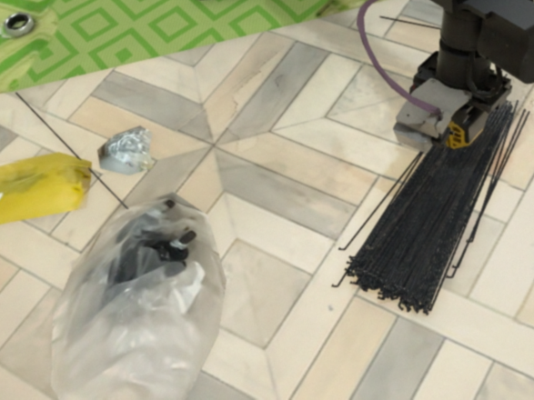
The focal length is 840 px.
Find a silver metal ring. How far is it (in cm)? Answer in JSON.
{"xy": [15, 18], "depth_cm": 136.5}
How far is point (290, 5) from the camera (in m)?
1.289
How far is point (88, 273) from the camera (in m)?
1.042
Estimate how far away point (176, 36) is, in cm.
128.7
